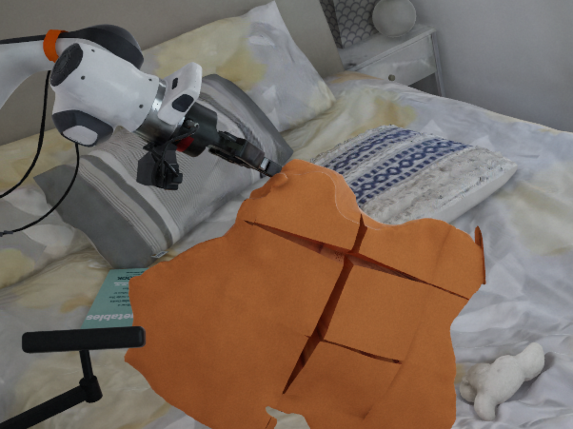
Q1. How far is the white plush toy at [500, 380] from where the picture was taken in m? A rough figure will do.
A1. 2.3 m

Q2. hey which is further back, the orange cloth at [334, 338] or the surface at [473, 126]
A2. The surface at [473, 126]

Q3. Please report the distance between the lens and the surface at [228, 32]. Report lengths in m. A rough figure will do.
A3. 3.6 m

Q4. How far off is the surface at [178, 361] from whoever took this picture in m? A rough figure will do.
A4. 2.0 m

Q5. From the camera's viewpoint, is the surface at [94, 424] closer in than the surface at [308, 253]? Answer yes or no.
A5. No

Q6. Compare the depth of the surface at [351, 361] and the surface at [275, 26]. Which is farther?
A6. The surface at [275, 26]

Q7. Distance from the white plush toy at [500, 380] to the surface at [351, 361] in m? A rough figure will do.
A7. 0.5 m

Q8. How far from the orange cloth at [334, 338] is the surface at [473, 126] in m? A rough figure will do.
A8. 1.5 m

